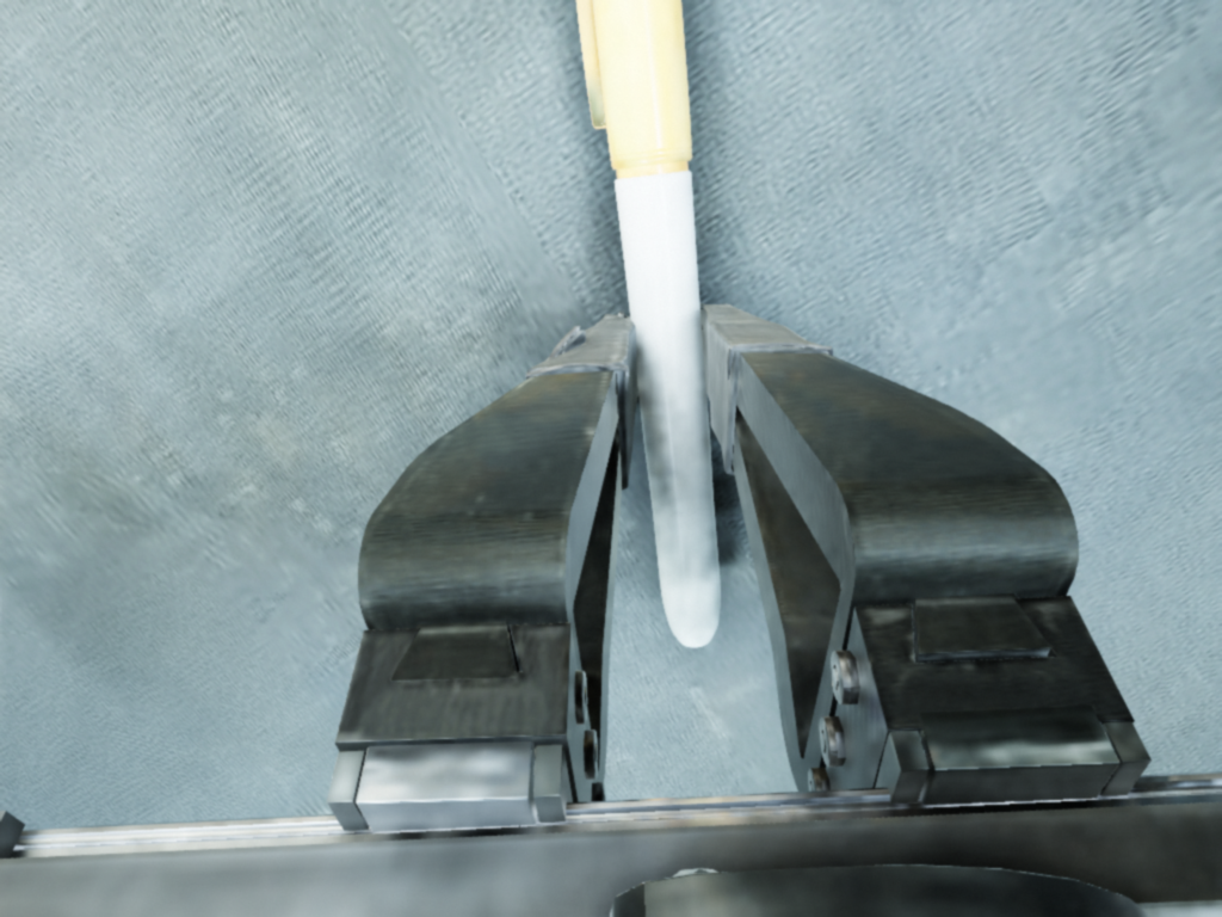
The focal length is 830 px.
**What distance is the white pen near (684, 531) from the camera at? Give it in metres.**
0.148 m.

**How wide is the white pen near (684, 531), so I know how far to open the claw? Give it in metres.**
0.011 m.

**Measure the white pen near (684, 531) for me, longest side. Give it in metres.**
0.085 m.

